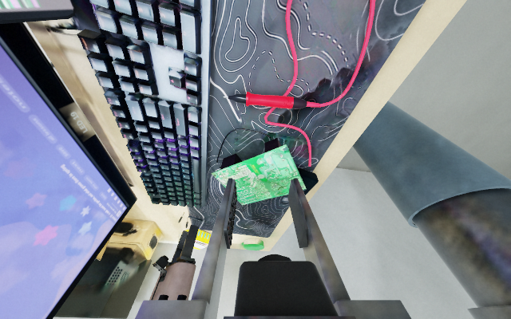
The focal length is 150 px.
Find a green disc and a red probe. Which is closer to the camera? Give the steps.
Green disc: pixel (251, 246), depth ≈ 64.1 cm
Red probe: pixel (283, 104), depth ≈ 21.4 cm
Depths: 21.4 < 64.1
Answer: red probe
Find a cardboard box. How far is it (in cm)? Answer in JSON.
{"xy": [133, 229], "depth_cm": 51.9}
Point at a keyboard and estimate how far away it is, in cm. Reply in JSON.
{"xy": [157, 32], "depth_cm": 15.4}
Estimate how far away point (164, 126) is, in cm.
23.2
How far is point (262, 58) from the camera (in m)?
0.19
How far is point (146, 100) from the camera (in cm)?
20.5
